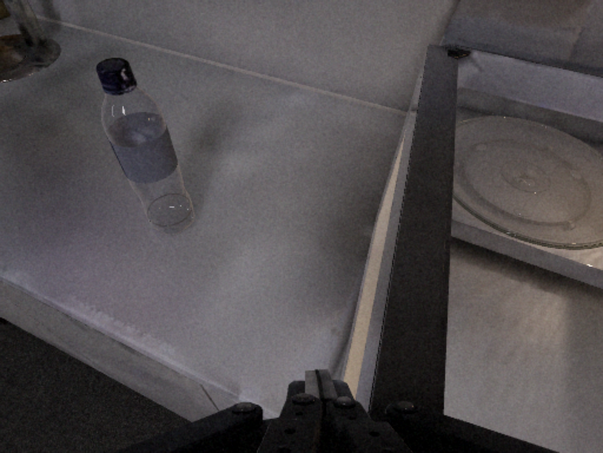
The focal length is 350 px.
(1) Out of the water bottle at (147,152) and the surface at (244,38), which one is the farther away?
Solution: The surface at (244,38).
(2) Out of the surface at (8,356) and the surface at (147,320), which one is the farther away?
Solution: The surface at (8,356).
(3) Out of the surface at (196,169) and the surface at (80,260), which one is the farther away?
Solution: The surface at (196,169).
